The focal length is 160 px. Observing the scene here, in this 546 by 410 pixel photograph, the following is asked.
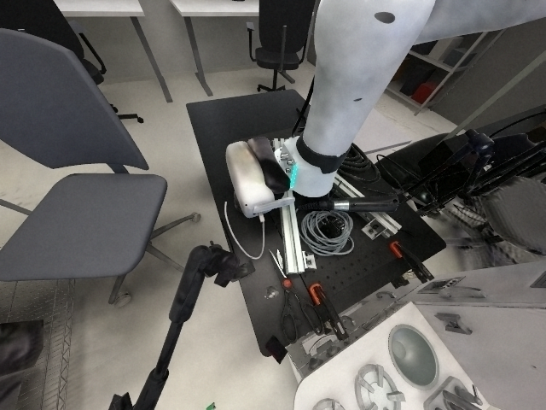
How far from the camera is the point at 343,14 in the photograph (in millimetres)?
141

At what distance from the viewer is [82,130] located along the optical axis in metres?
0.590

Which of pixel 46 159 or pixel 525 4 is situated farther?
pixel 46 159

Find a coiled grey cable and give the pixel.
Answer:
(349, 225)

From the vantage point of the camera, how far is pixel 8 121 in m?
0.537

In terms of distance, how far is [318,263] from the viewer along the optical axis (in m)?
0.406

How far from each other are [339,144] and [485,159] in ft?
1.280

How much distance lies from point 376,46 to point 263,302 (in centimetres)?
44.7

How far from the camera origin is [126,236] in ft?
2.061

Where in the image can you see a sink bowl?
(408, 346)

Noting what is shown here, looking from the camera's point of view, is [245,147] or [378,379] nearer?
[245,147]

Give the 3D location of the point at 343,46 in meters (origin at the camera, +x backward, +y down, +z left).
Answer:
(-0.155, -0.155, -0.069)

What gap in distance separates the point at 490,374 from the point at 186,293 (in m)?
0.876

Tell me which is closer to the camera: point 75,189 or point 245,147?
point 245,147

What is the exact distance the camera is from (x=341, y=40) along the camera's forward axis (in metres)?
0.152

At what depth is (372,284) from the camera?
15.74 inches

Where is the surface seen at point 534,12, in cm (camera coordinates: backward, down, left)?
(-14.4, -17.6, -23.9)

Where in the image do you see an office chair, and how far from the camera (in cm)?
(64,232), 61.3 cm

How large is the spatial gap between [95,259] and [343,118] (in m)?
0.896

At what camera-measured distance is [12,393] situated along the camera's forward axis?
61.2cm
